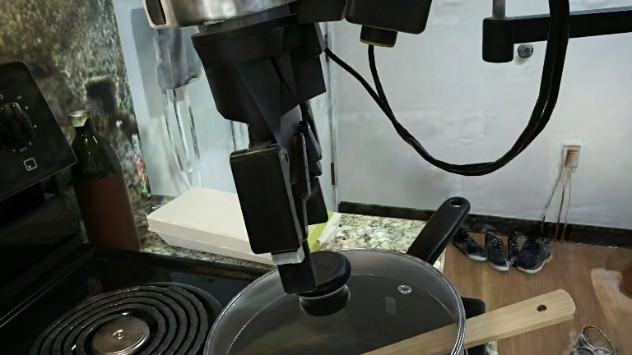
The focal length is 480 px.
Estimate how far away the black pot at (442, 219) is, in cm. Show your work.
True span ≈ 3.3 cm
Opposite edges: (428, 221), (452, 238)
Apparent span = √((452 − 428)² + (238 − 221)²) = 29 px
Depth = focal length × true span ÷ apparent span = 480 × 3.3 ÷ 29 = 54.6 cm
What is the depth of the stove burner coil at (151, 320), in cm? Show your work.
True span ≈ 18.3 cm
Opposite edges: (55, 320), (207, 320)
Apparent span = 207 − 55 = 152 px
Depth = focal length × true span ÷ apparent span = 480 × 18.3 ÷ 152 = 57.8 cm
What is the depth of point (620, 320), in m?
1.821
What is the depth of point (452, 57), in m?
2.159
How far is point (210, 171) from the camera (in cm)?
132.9
